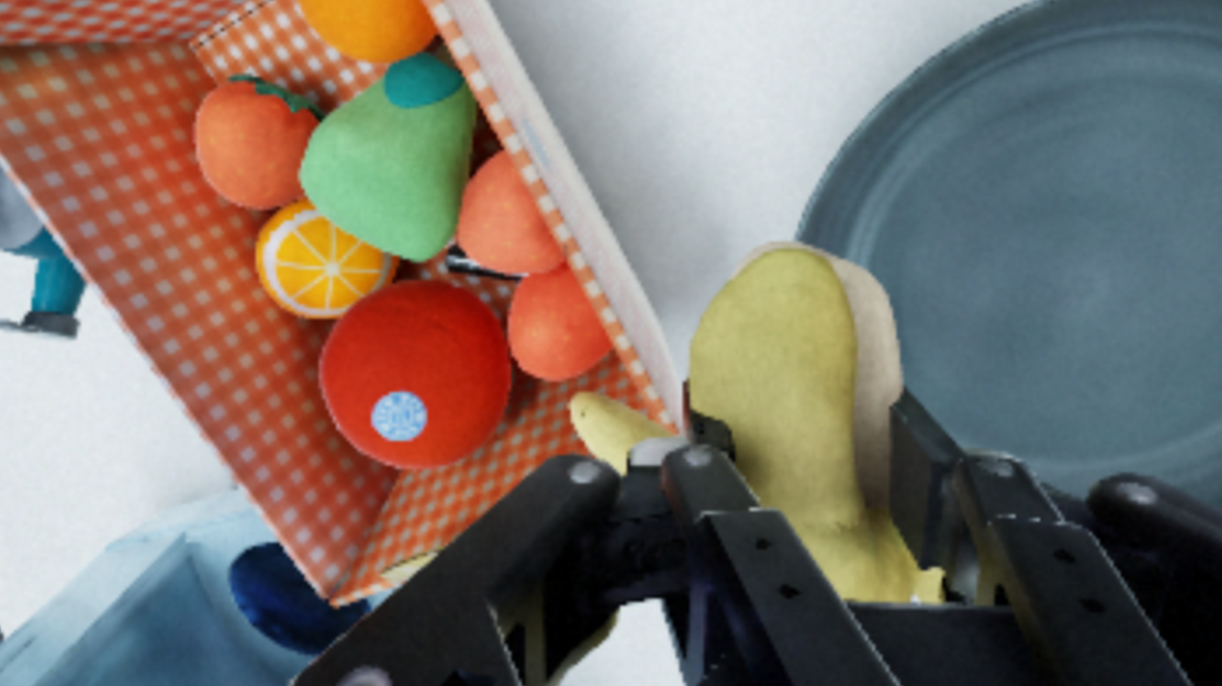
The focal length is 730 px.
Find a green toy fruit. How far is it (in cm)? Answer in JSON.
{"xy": [404, 131], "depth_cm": 27.5}
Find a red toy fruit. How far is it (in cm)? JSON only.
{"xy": [274, 138], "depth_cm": 28.6}
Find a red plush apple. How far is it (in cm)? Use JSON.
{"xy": [449, 358], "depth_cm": 29.5}
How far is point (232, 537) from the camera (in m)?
0.394
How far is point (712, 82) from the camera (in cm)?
30.3
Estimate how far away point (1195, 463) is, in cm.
32.0
